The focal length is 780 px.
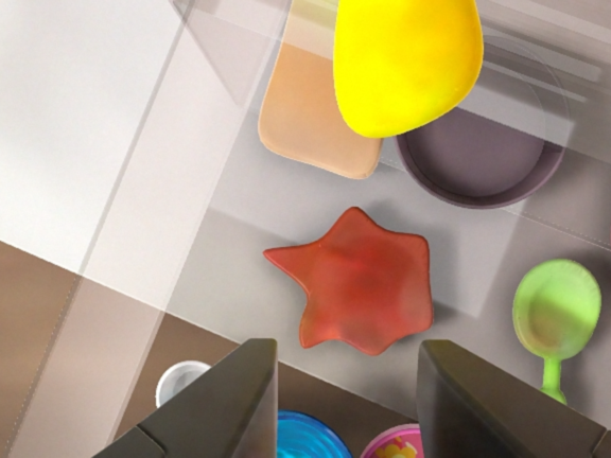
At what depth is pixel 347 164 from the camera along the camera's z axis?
11.98 inches

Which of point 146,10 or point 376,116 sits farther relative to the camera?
point 146,10

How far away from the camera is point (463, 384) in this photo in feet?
0.289

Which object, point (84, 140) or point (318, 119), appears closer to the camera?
point (318, 119)

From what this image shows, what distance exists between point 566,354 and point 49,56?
0.809ft

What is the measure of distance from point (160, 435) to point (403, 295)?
23.5 centimetres

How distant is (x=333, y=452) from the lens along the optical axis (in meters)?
0.281

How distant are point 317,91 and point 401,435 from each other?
13.6cm

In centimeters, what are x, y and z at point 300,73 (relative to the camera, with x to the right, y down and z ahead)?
(-0.2, -6.2, 30.8)

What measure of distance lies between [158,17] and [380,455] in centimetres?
20.3

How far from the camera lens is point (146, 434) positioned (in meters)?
0.073

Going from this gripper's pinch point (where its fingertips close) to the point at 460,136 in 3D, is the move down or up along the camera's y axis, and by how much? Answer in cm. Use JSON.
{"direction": "up", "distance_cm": 5.8}

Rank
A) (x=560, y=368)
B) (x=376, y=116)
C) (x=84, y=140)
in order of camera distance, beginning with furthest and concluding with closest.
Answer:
1. (x=84, y=140)
2. (x=560, y=368)
3. (x=376, y=116)

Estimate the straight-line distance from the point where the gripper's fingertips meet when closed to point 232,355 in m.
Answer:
0.020

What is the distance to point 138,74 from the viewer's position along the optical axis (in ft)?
1.088

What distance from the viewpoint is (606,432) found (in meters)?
0.075

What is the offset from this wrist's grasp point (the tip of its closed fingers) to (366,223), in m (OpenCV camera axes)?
(0.018, -0.023, 0.197)

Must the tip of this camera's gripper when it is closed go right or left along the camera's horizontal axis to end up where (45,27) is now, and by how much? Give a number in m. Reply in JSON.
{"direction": "left", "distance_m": 0.119}

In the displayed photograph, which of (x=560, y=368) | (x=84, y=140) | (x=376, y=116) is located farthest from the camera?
(x=84, y=140)

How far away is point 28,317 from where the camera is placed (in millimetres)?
987

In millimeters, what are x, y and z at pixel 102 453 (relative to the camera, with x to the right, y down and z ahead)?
(-18, 20, 68)

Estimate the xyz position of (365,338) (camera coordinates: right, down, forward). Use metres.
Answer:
(0.023, 0.043, 0.303)

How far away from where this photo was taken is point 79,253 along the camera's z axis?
12.89 inches

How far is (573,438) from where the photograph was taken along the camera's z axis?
0.239 ft

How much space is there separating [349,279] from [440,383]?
0.210 metres

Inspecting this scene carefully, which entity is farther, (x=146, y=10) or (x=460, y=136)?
(x=146, y=10)

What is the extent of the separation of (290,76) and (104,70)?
3.33 inches
